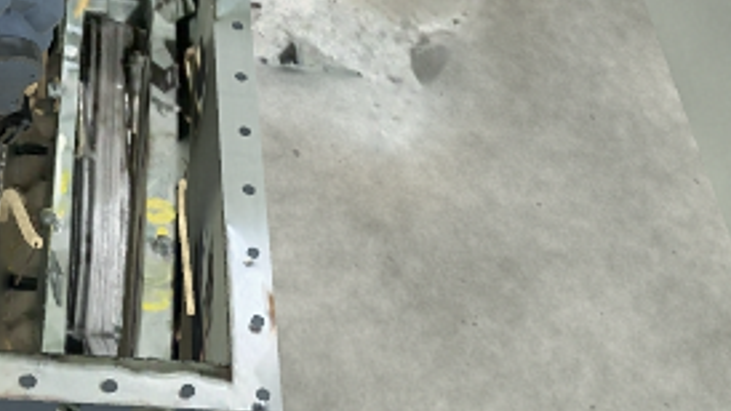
the grey rectangular metal housing near x=70, y=382 depth from viewpoint (meters): 0.90
camera-to-point x=220, y=110 distance (meters): 1.15
camera-to-point x=6, y=65 distance (meters): 0.70
point x=41, y=86 camera range (meters): 1.26
line length the grey rectangular metal housing near x=70, y=382 to point x=174, y=401 (meters): 0.10
